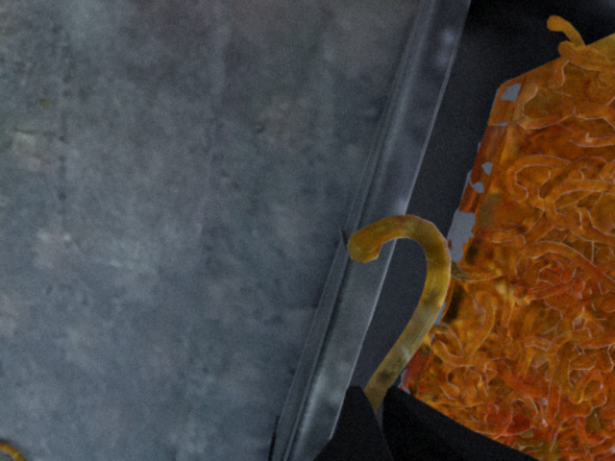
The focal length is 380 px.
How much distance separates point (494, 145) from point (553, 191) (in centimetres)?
4.2

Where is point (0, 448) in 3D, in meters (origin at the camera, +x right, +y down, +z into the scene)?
(-0.202, 0.143, 0.250)

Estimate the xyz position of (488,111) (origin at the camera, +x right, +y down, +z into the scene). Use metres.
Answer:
(0.099, -0.065, 0.208)

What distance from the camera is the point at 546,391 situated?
168 mm

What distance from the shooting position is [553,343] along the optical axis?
15.4 centimetres

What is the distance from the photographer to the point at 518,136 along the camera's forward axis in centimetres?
17.0

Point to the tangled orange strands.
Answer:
(558,84)

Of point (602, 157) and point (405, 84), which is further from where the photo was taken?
point (602, 157)

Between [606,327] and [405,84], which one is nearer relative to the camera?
[405,84]

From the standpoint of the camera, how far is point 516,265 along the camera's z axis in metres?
0.16

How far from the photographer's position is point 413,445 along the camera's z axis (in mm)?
71

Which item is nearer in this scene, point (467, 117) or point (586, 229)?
point (586, 229)

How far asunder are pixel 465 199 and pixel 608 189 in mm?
62

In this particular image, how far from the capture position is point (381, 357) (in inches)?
9.37

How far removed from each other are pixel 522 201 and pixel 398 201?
0.07 m

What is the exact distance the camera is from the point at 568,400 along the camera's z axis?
0.16 meters

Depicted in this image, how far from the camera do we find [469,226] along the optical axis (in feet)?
0.62
